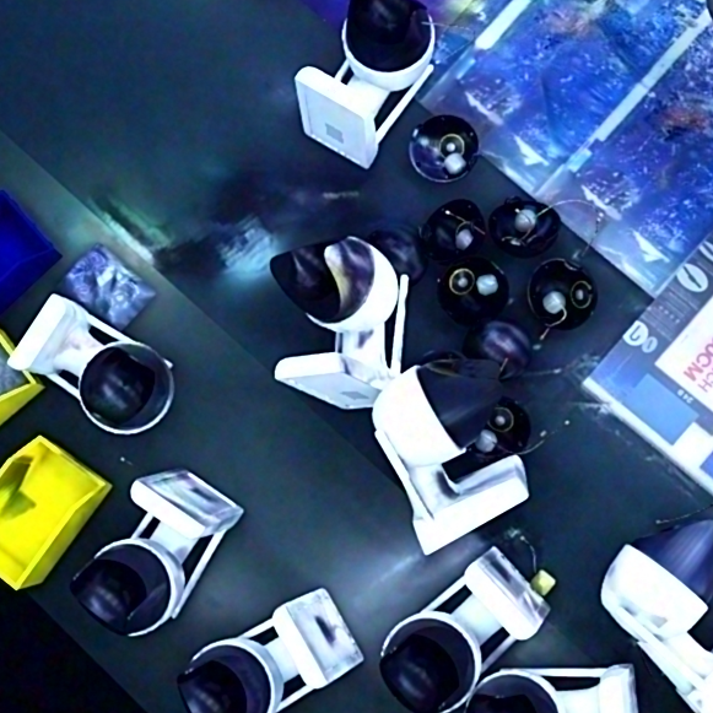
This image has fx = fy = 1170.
Say the depth of the housing located at <427, 422>.
A: 233 centimetres B: 410 centimetres C: 722 centimetres D: 132 centimetres
D
Which is nearer in depth, point <481, 142> or point <671, 589>?
A: point <671, 589> B: point <481, 142>
A
What is the depth value of the black dome cover located at <550, 279>?
A: 148 centimetres B: 80 centimetres
A
I want to know how far point <676, 22> is from the camera.
A: 254 centimetres B: 424 centimetres C: 91 centimetres D: 152 centimetres
D
How far off is point <670, 203> from whoever took this picture?
A: 148 centimetres B: 222 centimetres
A
At what distance from the camera does point <608, 223> appear?
A: 98 centimetres B: 149 centimetres
B
